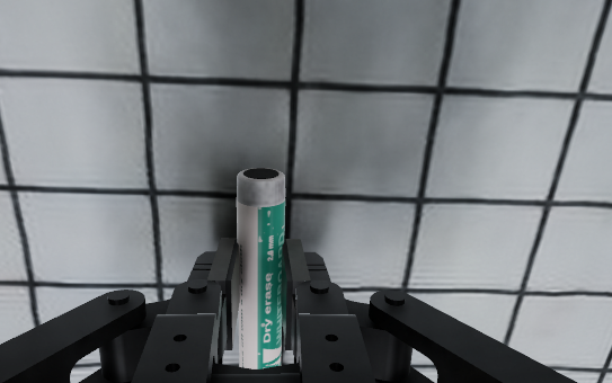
Find out if the point at (143,145) is farther than 230 millimeters from the camera
[A] Yes
[B] No
B
Depth reading at the point at (502,175)?
[A] 165 millimeters
[B] 114 millimeters
[C] 239 millimeters
[D] 79 millimeters
A
Estimate the camera's range to the point at (89,144).
[A] 210 millimeters
[B] 149 millimeters
B
Has the point at (143,177) got more than 100 millimeters of space between it and the camera?
[A] No
[B] Yes
B
